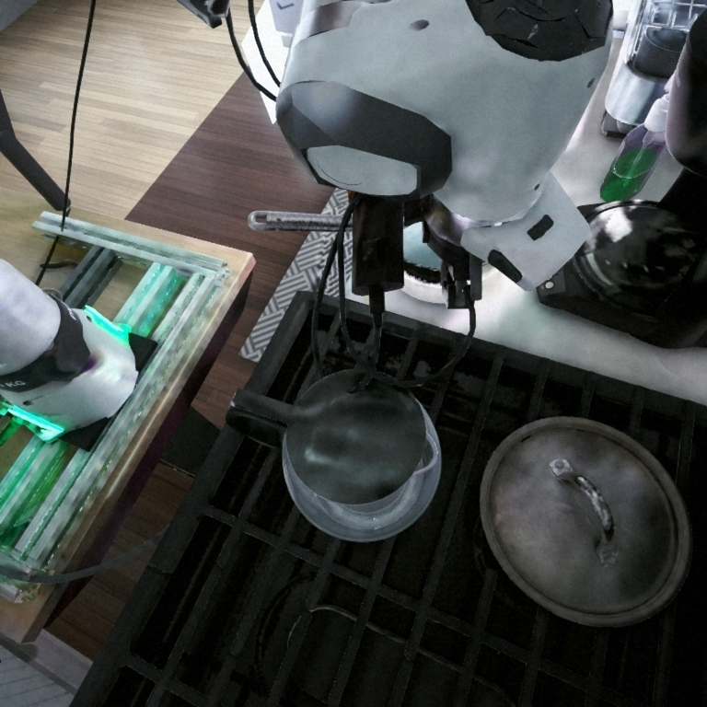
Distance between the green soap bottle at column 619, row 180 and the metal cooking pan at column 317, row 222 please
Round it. The distance of the green soap bottle at column 619, row 180 from the metal cooking pan at column 317, row 222 is about 0.42 meters.
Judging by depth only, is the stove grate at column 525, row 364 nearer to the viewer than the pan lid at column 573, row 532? No
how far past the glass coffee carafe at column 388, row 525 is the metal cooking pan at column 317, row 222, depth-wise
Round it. The depth of the metal cooking pan at column 317, row 222 exceeds that of the glass coffee carafe at column 388, row 525 by 0.19 meters.
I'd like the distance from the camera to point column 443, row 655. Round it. The depth of point column 443, row 655 is 0.46 meters.
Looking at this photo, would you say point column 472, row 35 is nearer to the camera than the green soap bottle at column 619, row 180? Yes
